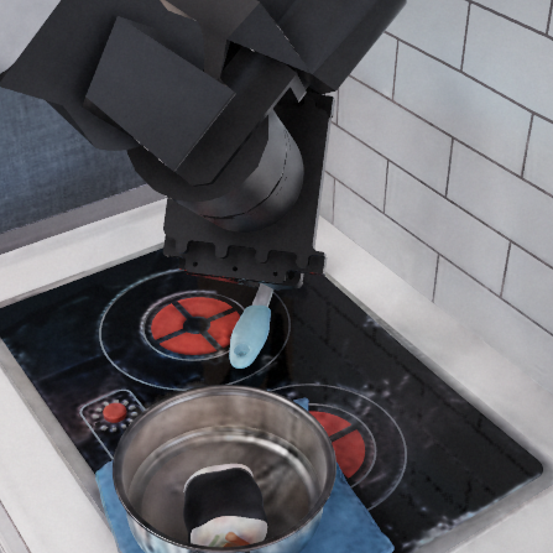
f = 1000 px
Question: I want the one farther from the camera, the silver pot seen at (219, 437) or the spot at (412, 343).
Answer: The spot at (412, 343) is the farther one.

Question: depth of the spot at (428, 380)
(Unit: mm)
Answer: 531 mm from the camera.

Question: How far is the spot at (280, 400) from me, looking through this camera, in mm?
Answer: Its depth is about 470 mm.

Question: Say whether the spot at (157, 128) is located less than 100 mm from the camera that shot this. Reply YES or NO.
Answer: NO

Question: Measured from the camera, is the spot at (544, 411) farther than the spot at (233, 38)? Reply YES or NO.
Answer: YES

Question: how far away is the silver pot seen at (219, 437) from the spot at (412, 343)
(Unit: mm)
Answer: About 134 mm, straight-line.

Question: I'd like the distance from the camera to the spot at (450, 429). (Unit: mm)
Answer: Approximately 502 mm.

